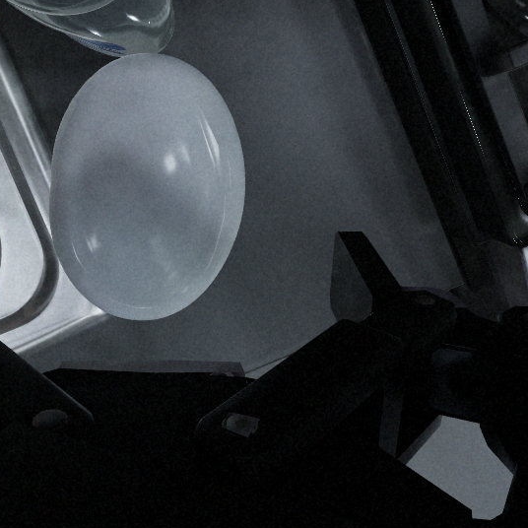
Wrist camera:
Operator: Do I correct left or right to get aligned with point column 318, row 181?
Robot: Right
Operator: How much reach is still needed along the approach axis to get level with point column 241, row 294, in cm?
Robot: About 18.3 cm
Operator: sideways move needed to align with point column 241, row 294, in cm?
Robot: Right 3.8 cm
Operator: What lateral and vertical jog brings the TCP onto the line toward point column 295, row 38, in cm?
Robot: Right 6.6 cm, then up 3.0 cm
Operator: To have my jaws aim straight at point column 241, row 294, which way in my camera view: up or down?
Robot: Down
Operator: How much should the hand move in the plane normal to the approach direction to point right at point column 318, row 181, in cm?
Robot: Right 8.0 cm, then down 4.6 cm
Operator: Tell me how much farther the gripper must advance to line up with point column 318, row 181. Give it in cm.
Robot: About 19.7 cm
